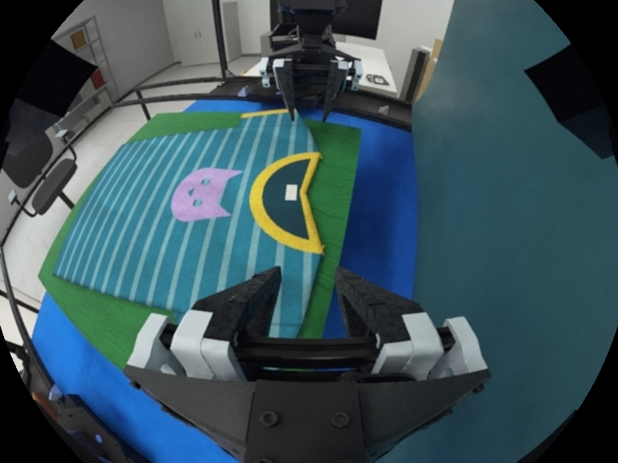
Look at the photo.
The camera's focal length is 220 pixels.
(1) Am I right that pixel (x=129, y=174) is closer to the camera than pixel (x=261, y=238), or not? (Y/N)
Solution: N
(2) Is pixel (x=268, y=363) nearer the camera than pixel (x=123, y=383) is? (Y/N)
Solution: Y
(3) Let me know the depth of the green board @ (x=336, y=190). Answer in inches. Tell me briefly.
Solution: Around 10.2 inches.
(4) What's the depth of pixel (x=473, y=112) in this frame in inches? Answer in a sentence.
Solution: It's about 9.4 inches away.
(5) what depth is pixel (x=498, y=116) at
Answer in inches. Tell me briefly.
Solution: Close to 6.8 inches.
